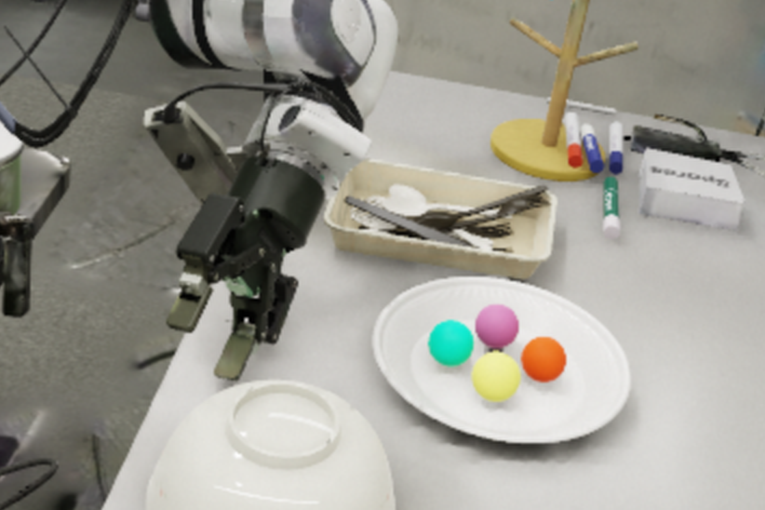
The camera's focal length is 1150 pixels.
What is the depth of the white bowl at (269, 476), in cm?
79.1
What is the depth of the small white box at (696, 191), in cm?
129.9
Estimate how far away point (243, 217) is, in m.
0.88
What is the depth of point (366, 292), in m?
1.08
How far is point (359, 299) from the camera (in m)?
1.06
